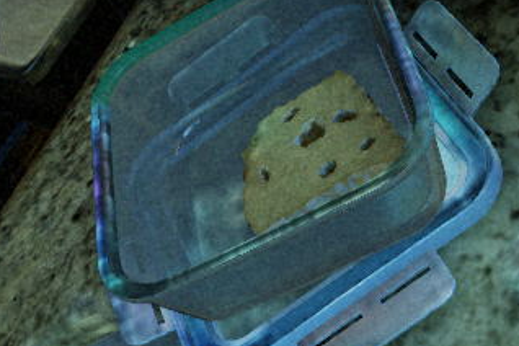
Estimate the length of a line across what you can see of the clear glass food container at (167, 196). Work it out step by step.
True span ≈ 16.5 cm
Edge pixels: (94, 213), (416, 67)
Span in the image = √((416 - 94)² + (213 - 67)²) = 354 px
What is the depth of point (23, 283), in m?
0.572
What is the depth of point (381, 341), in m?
0.408
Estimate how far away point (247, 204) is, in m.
0.470
